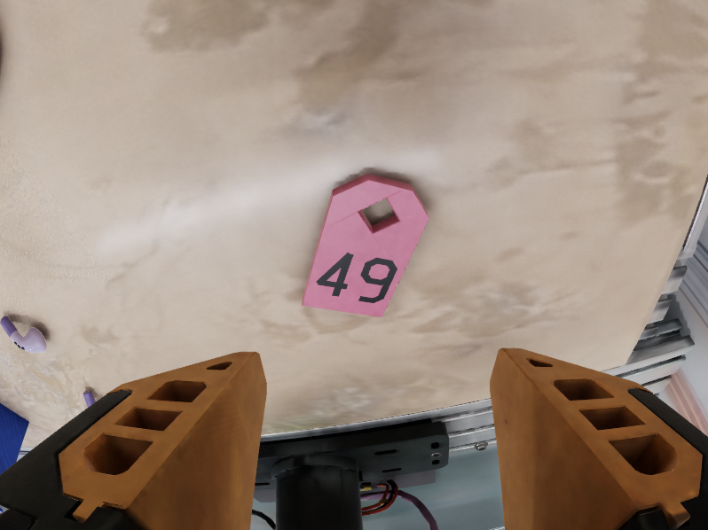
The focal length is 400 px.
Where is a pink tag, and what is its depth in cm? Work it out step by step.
Location: (336, 276)
Edges: (319, 234), (409, 259)
Span in pixels = √((409 - 319)² + (259 - 234)²) = 93 px
True span ≈ 3.6 cm
Distance from the camera = focal length · true span / span in pixels = 400 · 3.6 / 93 = 15.5 cm
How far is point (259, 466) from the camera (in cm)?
27.2
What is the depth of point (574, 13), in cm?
8.8
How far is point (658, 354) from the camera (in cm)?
24.3
